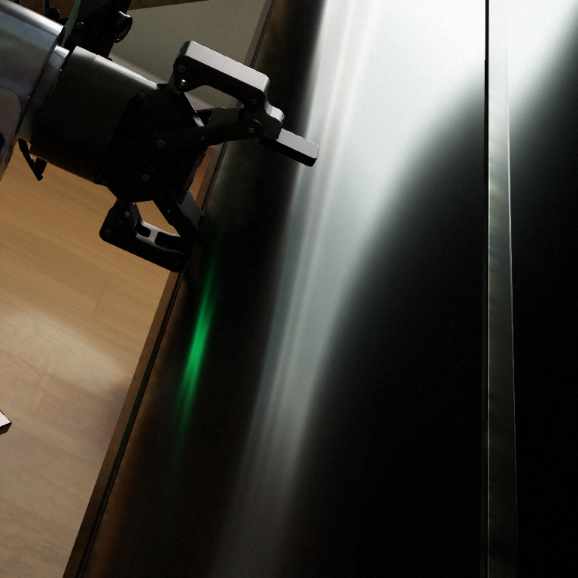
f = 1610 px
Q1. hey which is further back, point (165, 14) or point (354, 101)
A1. point (165, 14)

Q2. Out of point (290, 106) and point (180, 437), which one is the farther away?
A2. Point (290, 106) is deeper.

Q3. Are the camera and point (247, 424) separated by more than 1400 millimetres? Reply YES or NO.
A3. NO

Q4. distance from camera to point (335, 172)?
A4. Depth: 1048 millimetres.

